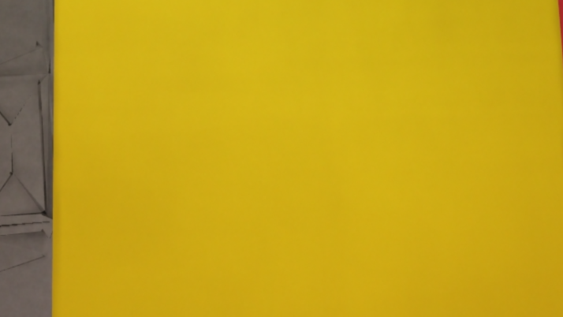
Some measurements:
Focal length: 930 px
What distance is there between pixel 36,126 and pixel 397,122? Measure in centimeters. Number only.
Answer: 64
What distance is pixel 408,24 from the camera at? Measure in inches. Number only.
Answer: 5
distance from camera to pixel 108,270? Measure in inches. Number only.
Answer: 5
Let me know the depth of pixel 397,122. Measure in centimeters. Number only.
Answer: 14
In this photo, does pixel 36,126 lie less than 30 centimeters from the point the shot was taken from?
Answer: no
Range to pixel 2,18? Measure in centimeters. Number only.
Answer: 76
